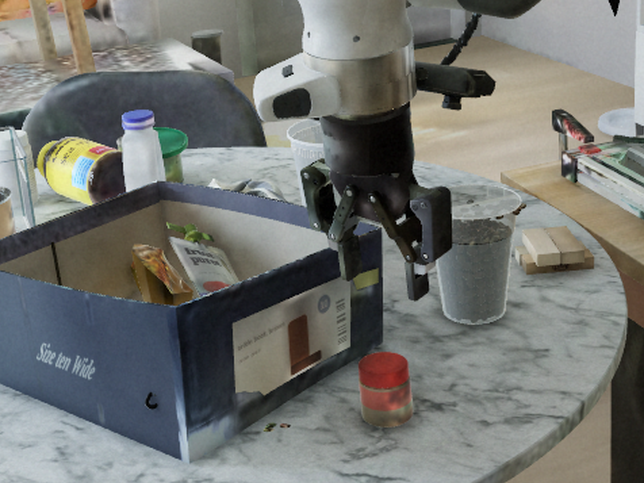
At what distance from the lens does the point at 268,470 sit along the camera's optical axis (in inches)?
42.46

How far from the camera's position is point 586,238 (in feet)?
4.900

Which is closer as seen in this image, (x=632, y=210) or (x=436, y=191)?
(x=436, y=191)

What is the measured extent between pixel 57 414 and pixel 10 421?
0.043 meters

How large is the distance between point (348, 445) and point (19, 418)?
0.310m

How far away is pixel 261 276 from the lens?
112.1 centimetres

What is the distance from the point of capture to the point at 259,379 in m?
1.142

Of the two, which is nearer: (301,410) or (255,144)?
(301,410)

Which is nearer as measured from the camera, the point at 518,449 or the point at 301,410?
the point at 518,449

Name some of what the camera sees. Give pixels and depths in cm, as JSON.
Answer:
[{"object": "translucent plastic cup", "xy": [472, 204], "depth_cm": 127.9}, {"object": "small red lidded jar", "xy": [387, 401], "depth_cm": 111.6}]

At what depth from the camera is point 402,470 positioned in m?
1.065

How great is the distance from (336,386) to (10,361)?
0.310m

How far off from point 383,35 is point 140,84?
1213 millimetres

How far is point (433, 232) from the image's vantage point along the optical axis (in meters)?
1.038

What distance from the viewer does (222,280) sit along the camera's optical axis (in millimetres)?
1318

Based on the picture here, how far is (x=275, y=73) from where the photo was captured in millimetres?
1036

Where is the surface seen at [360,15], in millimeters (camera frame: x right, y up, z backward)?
(29, 169, -970)

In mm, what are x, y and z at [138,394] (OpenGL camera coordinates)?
(-157, -131, -1112)
